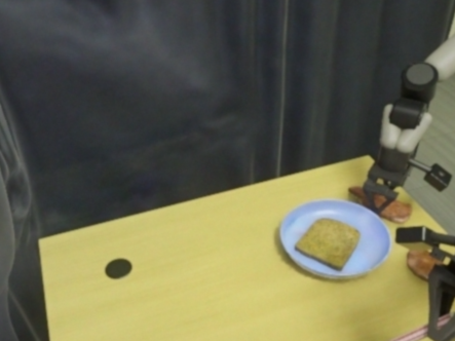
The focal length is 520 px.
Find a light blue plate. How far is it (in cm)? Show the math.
Position in the image: (372, 247)
Endpoints: (281, 238), (391, 238)
Apparent size = 391 − 281 = 110 px
Actual size ≈ 20.9 cm
Distance = focal length × actual size ÷ apparent size = 520 × 20.9 ÷ 110 = 98.8 cm
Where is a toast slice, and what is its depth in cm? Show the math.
Position in the image: (334, 239)
Endpoints: (307, 230), (352, 253)
Apparent size = √((352 − 307)² + (253 − 230)²) = 51 px
Actual size ≈ 10.0 cm
Distance = focal length × actual size ÷ apparent size = 520 × 10.0 ÷ 51 = 102.0 cm
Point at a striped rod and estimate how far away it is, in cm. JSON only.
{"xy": [416, 334], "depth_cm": 63.4}
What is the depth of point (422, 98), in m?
0.962
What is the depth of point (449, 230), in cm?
203.2
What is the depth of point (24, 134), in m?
1.456
